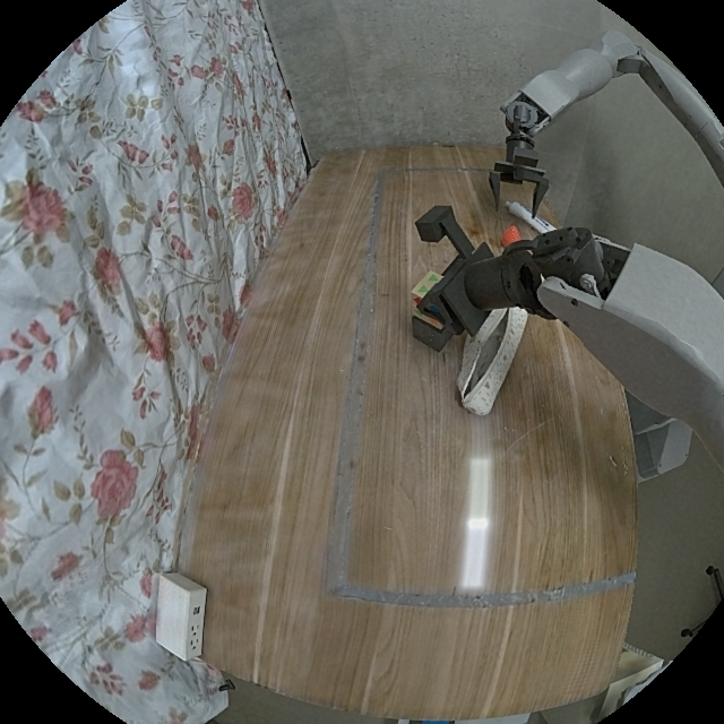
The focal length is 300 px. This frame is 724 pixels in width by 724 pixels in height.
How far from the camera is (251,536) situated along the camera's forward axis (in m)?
0.37

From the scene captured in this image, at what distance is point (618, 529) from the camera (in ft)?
0.89

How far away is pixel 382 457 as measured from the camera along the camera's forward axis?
401mm

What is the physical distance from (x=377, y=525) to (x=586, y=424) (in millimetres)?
347

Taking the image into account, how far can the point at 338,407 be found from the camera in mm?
450

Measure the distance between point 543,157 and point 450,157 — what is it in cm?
40.5

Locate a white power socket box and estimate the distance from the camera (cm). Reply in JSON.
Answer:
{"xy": [181, 640], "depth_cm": 24.6}

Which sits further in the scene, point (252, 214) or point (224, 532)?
point (252, 214)

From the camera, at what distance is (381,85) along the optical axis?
69.2 centimetres

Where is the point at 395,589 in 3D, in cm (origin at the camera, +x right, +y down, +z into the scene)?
(4.4, 29.8, 30.7)

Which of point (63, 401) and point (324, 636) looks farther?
point (324, 636)

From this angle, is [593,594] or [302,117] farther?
[302,117]

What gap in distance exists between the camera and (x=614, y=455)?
1.064 ft

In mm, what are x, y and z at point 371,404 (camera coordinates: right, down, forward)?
(14, 64, 443)

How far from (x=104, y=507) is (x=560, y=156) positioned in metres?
1.52

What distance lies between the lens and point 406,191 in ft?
2.35

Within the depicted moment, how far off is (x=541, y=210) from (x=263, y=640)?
1062 mm

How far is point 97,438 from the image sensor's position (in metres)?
0.22
